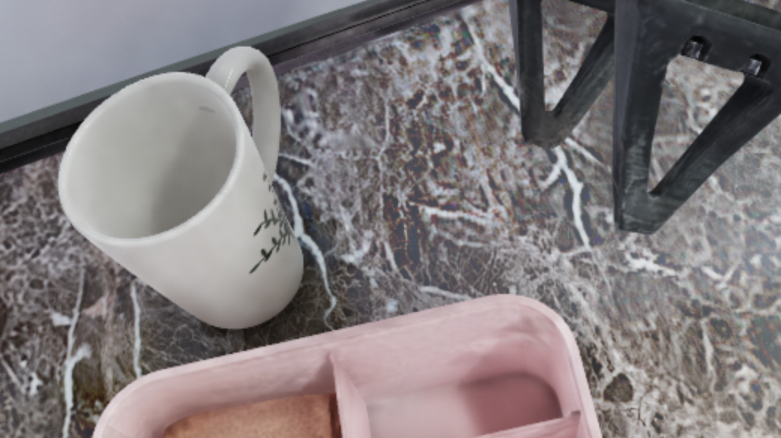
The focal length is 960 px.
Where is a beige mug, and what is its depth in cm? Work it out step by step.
Location: (168, 171)
Edges: (158, 75), (194, 316)
Apparent span = √((194 - 158)² + (316 - 75)²) = 244 px
Physical span ≈ 13.3 cm
Depth = focal length · physical span / apparent span = 960 · 13.3 / 244 = 52.3 cm
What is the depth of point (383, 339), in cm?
47.3
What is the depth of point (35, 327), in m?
0.585
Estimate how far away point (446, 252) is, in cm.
57.3
